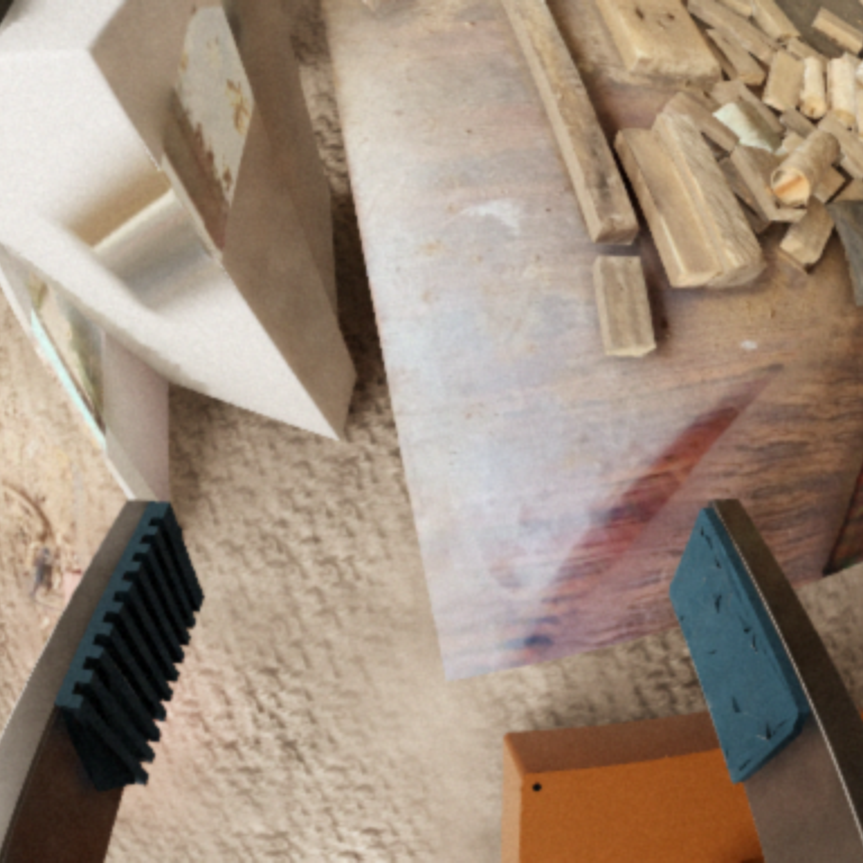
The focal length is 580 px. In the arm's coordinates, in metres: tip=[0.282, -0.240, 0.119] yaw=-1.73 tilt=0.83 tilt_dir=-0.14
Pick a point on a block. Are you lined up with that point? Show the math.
Block: at (807, 230)
Spot straight below the gripper: (435, 568)
Gap right in the picture ≈ 0.203 m
Gap up in the picture ≈ 0.166 m
Picture right, in the arm's axes = (cos(yaw), sin(yaw)) = (cos(-1.73), sin(-1.73)) = (-0.159, -0.987)
Picture up, in the arm's axes = (-sin(yaw), cos(yaw)) = (0.987, -0.159)
Move = gap right · picture right + gap up · picture up = 0.203 · (-0.159, -0.987) + 0.166 · (0.987, -0.159) = (0.132, -0.227) m
Target = tip + move = (0.282, -0.240) + (0.132, -0.227) = (0.414, -0.467) m
Length of the move = √(0.132² + (-0.227)²) = 0.263 m
Lined up (within 0.02 m)? 0.263 ≥ 0.02, so no
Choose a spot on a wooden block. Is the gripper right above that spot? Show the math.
Wooden block: at (614, 300)
Spot straight below the gripper: (435, 568)
Gap right in the picture ≈ 0.080 m
Gap up in the picture ≈ 0.114 m
Picture right, in the arm's axes = (cos(yaw), sin(yaw)) = (cos(-1.73), sin(-1.73)) = (-0.159, -0.987)
Picture up, in the arm's axes = (-sin(yaw), cos(yaw)) = (0.987, -0.159)
Move = gap right · picture right + gap up · picture up = 0.080 · (-0.159, -0.987) + 0.114 · (0.987, -0.159) = (0.100, -0.097) m
Target = tip + move = (0.282, -0.240) + (0.100, -0.097) = (0.382, -0.337) m
Length of the move = √(0.100² + (-0.097)²) = 0.139 m
Lined up (within 0.02 m)? 0.139 ≥ 0.02, so no
